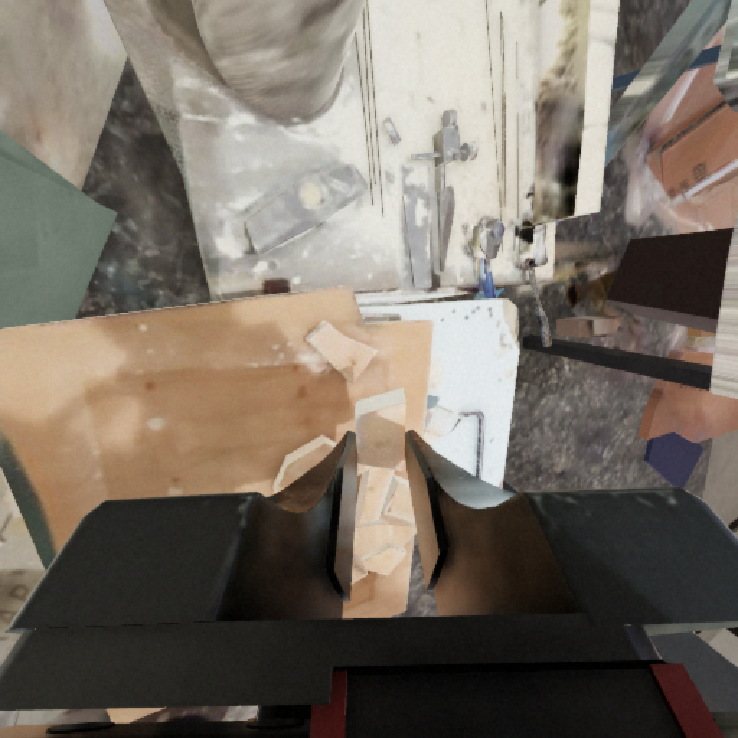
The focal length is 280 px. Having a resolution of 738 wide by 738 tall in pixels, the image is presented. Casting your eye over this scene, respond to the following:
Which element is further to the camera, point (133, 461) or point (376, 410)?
point (133, 461)

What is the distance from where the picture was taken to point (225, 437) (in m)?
0.19

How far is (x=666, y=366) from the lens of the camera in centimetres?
69.6

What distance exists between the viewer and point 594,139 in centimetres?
27.8

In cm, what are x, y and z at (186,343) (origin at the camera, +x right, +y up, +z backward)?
(-10.9, 1.5, -16.6)

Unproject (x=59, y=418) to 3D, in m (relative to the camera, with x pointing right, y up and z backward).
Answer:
(-0.172, -0.028, -0.155)

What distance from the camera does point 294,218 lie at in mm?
238

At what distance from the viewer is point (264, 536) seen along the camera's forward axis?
0.04 m

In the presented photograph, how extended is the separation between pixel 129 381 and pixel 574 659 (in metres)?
0.21

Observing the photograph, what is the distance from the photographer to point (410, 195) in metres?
0.28

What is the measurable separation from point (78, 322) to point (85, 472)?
0.293 ft

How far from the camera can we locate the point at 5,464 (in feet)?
0.50

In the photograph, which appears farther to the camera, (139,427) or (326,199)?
(326,199)

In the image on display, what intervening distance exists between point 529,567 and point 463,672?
0.01 meters

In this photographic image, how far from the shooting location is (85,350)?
0.15 meters

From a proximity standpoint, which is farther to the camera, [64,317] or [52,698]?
[64,317]

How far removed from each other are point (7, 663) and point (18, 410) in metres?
0.20
